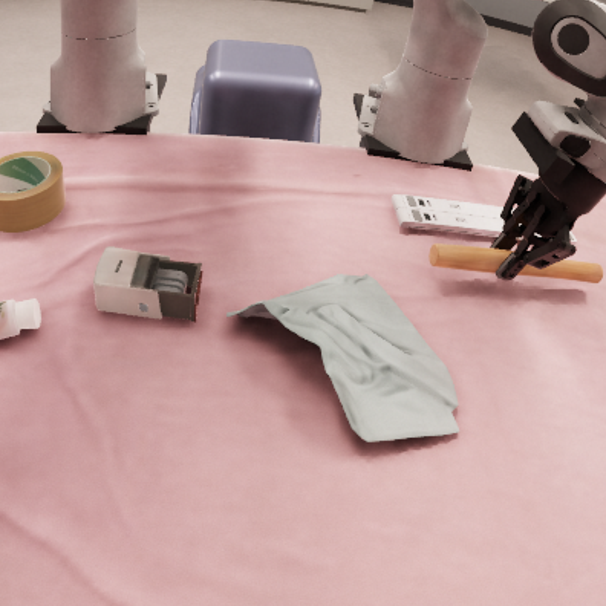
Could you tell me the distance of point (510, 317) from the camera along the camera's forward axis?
66.1 cm

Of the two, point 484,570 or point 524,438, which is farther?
point 524,438

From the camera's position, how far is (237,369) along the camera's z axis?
0.55m

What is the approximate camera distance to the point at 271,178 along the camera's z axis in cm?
78.5

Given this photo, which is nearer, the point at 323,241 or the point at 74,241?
the point at 74,241

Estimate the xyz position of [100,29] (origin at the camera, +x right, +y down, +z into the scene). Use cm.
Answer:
(-27.6, -37.1, 71.0)

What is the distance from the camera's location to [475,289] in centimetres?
68.6

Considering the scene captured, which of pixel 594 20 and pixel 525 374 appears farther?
pixel 525 374

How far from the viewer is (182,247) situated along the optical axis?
2.164 feet

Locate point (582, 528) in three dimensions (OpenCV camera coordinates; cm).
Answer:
(25.7, 20.5, 47.1)

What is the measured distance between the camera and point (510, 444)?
53.0 centimetres

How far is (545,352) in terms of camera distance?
0.63 meters

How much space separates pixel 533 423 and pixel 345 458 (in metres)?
0.20

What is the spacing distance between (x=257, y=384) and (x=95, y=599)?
0.24 meters

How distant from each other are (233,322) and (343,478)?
19.8 cm

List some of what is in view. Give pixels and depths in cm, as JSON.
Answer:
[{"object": "wooden rolling pin", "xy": [453, 253], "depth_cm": 65.0}, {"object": "cloth", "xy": [407, 392], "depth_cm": 53.3}, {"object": "long flat white slab", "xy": [475, 224], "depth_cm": 75.8}]

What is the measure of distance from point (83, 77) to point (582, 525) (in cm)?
82.2

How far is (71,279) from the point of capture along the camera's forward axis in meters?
0.60
